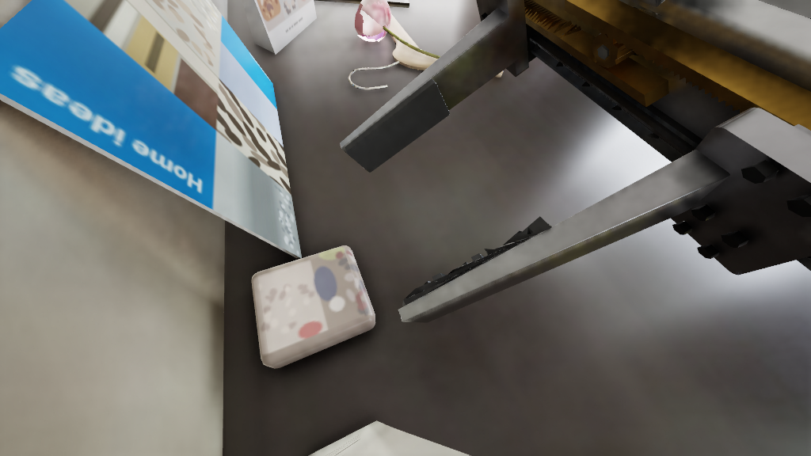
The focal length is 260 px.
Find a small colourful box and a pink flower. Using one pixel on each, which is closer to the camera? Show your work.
Small colourful box: at (297, 308), depth ≈ 14.2 cm
Pink flower: at (375, 22), depth ≈ 35.7 cm
Depths: 14.2 < 35.7
Closer to the camera: small colourful box
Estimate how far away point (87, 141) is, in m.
0.082
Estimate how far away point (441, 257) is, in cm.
19.2
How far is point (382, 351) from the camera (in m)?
0.153
